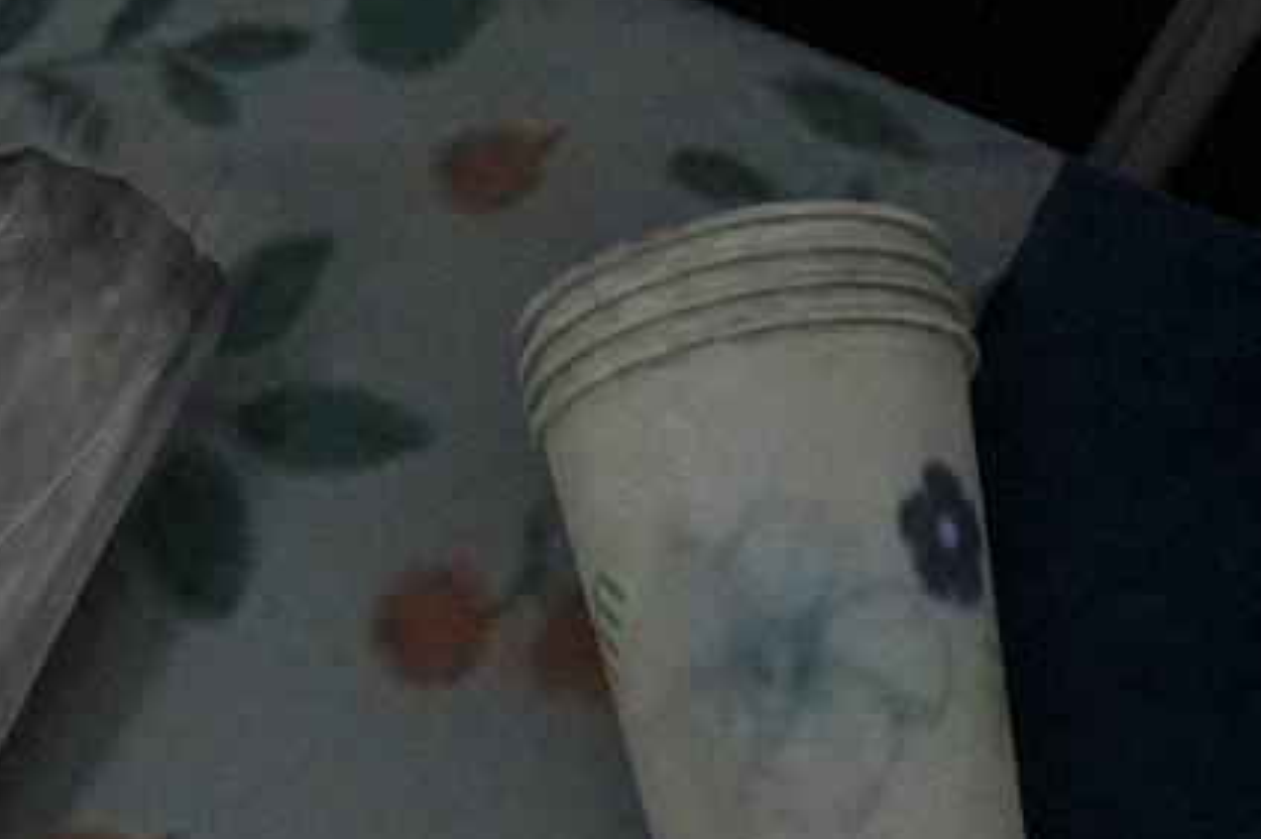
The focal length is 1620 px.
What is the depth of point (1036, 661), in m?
0.284
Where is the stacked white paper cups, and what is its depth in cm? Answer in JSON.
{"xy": [783, 664], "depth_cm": 22.6}
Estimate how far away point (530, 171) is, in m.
0.328
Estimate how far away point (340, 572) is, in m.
0.298
